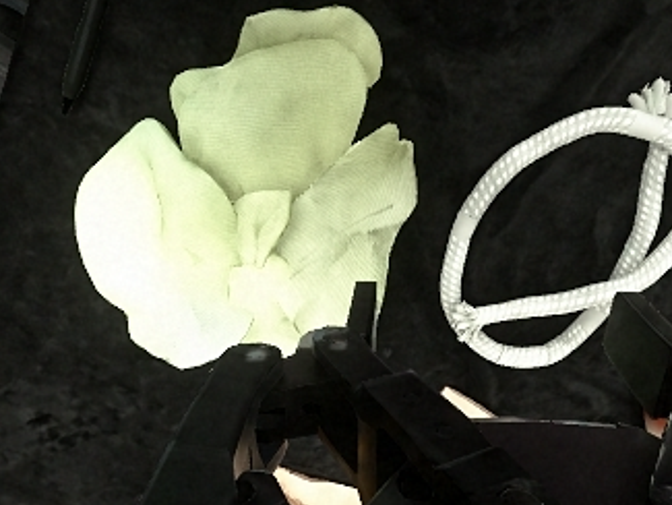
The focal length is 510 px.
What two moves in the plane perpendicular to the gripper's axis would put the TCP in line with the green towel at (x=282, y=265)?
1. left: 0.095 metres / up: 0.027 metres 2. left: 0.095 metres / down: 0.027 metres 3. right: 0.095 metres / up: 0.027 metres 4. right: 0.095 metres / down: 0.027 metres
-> 2.
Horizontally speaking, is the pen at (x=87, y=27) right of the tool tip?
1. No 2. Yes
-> 1.
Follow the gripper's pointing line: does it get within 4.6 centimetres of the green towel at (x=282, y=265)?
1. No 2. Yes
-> 1.
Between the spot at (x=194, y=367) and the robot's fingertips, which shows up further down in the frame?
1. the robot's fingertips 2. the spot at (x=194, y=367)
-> 2.
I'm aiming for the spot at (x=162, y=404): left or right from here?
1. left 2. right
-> 1.
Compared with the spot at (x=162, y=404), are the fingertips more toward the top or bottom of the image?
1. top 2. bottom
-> 1.
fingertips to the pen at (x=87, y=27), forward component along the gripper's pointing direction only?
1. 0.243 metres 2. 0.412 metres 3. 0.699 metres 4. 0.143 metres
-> 4.
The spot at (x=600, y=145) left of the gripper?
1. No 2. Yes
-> 1.
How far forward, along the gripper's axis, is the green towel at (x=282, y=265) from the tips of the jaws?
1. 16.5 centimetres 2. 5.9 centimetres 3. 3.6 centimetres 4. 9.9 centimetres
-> 4.
